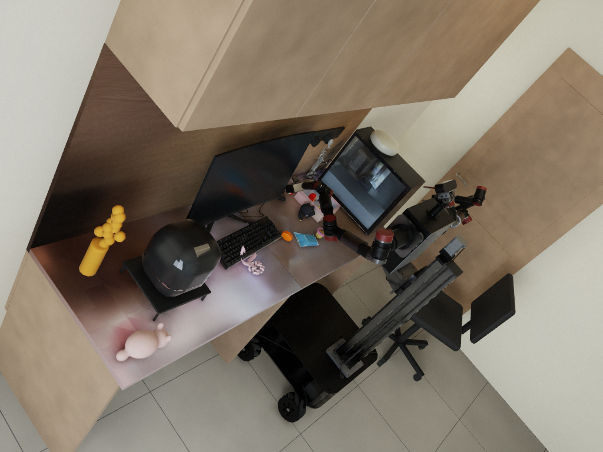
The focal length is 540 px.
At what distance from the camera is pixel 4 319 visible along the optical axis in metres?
2.160

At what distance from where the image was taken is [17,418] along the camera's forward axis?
2.222 metres

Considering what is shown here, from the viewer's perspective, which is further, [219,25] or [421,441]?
[421,441]

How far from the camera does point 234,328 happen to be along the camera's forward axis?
2.852 meters

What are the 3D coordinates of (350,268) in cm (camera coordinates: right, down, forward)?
(32.0, 27.4, 352.6)

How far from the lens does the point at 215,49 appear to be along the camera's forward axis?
1.211 m

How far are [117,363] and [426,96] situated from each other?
1.732 metres

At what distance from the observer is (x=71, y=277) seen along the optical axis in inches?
75.58

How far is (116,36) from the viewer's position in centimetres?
138.9

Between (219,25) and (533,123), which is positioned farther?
(533,123)

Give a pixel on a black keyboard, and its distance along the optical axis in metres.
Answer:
(259, 230), 2.618 metres

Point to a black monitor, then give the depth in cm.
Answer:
(271,169), 248.3 cm

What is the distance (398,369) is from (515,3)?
93.67 inches

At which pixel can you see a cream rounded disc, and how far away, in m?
[380,143], 2.970 m

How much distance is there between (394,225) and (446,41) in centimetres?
80.5

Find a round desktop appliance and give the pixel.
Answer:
(185,262)

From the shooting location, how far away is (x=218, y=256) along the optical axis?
1.977m

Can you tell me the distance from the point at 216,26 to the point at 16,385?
1815 millimetres

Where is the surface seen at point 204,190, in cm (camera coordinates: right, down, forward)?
(-37.7, -13.6, 209.5)

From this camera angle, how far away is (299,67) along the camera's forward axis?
1.482 meters

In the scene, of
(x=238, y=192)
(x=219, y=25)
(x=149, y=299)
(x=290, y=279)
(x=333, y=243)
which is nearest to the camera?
(x=219, y=25)
